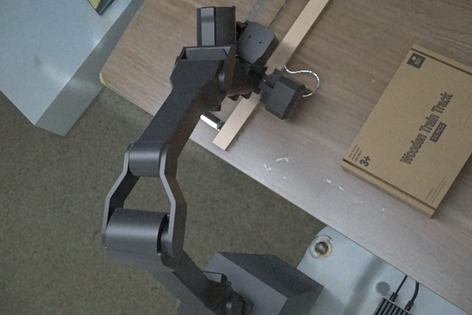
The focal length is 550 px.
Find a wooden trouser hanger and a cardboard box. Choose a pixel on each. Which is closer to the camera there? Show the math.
Wooden trouser hanger: pixel (316, 11), depth ≈ 94.3 cm
Cardboard box: pixel (414, 140), depth ≈ 79.9 cm
Comparison: 79.9 < 94.3
Answer: cardboard box
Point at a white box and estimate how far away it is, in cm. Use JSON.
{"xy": [77, 23], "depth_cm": 196.4}
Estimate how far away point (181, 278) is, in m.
0.66
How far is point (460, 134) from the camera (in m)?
0.78
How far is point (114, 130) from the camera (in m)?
2.06
